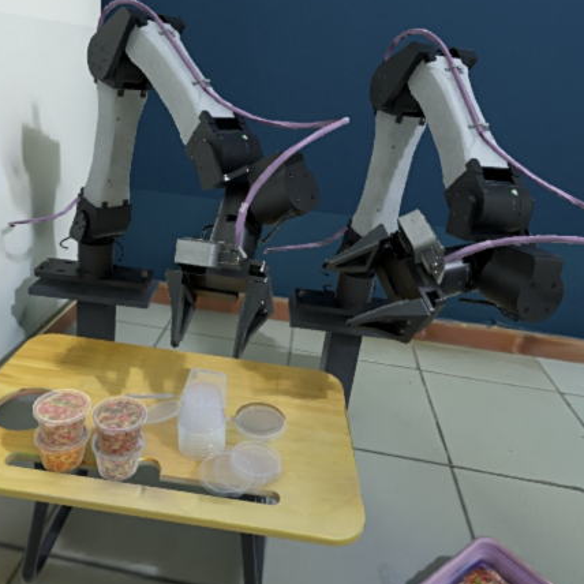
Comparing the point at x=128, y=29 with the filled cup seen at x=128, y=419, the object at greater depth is the point at x=128, y=29.
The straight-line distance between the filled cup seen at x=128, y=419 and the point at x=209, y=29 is 899 millimetres.
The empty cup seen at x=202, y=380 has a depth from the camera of 546 millimetres.
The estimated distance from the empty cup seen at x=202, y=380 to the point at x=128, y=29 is 458 millimetres.
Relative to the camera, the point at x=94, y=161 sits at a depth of 782 millimetres.
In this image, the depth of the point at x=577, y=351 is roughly 1359 millimetres.
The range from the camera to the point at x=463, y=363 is 1287 millimetres.
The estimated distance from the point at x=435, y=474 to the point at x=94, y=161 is 768 millimetres.
